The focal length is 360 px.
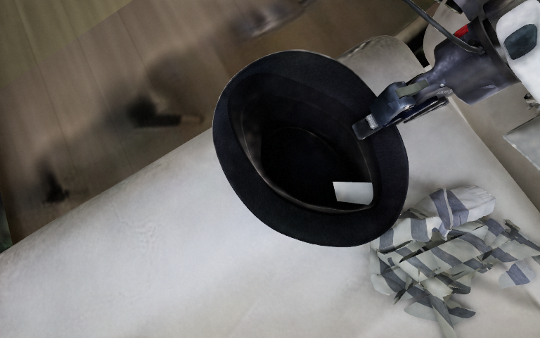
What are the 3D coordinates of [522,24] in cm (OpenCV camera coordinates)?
(20.7, -11.8, 29.8)

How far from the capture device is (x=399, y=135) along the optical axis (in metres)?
0.443

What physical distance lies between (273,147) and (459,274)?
303 mm

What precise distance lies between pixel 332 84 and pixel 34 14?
150.7cm

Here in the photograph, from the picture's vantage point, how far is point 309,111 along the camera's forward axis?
1.718ft

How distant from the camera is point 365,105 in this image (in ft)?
1.502

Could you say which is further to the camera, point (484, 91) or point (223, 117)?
point (223, 117)

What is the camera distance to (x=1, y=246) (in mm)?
1124

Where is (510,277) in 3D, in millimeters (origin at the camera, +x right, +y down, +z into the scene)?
(319, 143, 481)

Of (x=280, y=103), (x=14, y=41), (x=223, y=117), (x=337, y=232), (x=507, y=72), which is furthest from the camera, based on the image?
(x=14, y=41)

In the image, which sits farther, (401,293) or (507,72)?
(401,293)

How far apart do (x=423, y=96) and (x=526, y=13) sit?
107mm

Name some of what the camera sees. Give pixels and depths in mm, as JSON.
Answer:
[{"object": "black hat", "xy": [300, 119], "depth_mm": 546}, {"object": "striped towel", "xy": [448, 250], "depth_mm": 464}]

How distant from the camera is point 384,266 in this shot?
1.573ft

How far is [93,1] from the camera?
4.569ft

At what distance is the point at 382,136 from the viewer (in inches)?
17.76

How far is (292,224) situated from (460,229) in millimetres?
234

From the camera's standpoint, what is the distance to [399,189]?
1.441 feet
